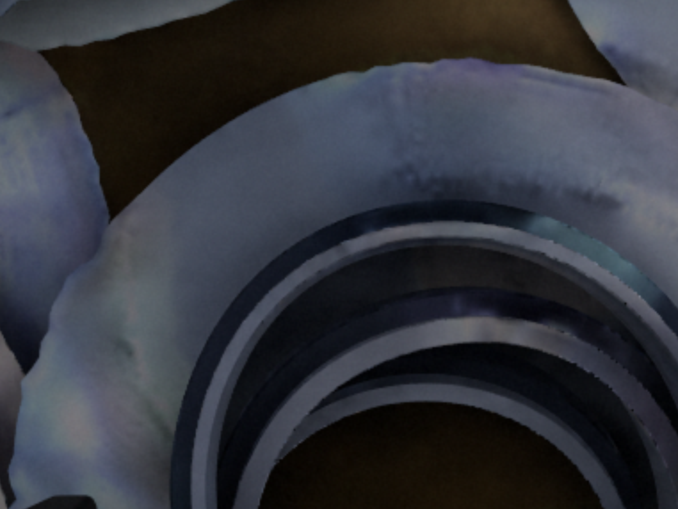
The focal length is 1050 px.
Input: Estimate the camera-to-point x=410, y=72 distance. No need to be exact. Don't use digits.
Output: fourteen centimetres
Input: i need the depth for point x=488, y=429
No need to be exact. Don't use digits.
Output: sixteen centimetres
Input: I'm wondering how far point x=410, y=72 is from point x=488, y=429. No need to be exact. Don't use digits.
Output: six centimetres
